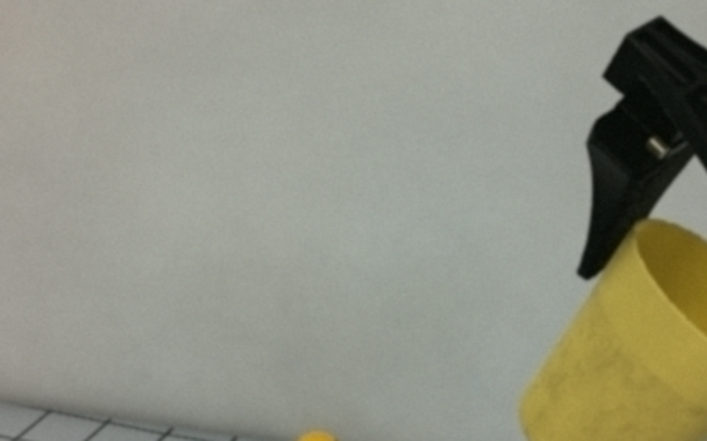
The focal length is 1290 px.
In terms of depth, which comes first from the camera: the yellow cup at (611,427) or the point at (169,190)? The yellow cup at (611,427) is nearer the lens.
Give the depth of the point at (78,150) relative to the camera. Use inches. The camera is 32.3 inches from the point at (78,150).
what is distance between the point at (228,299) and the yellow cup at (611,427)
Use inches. About 16.9 inches.
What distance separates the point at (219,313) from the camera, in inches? I'd estimate 32.7 inches.
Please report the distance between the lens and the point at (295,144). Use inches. Estimated at 30.2 inches.
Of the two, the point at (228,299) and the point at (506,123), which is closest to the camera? The point at (506,123), I think.
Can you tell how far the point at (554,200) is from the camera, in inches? 28.4 inches or so.
